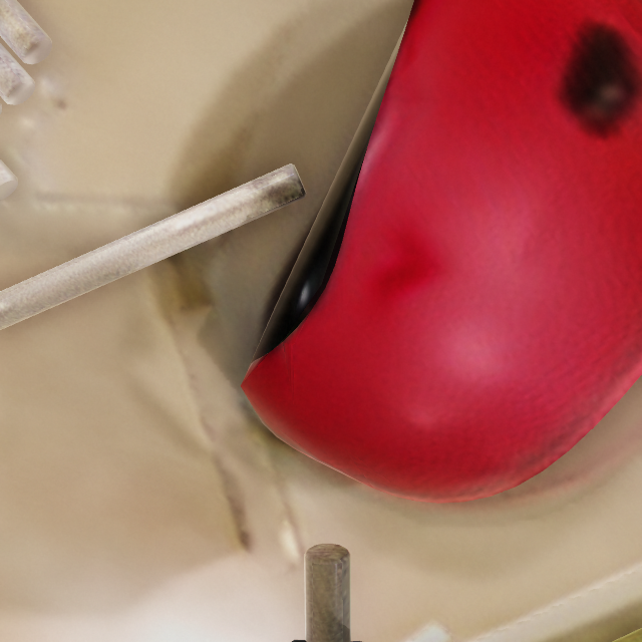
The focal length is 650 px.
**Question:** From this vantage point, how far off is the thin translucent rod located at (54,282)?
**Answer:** Looks like 12.2 cm.

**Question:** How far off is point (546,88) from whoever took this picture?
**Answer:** I'd say 9.3 cm.

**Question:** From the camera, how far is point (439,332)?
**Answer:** Close to 9.6 cm.

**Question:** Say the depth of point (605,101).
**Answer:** Roughly 9.5 cm from the viewpoint.

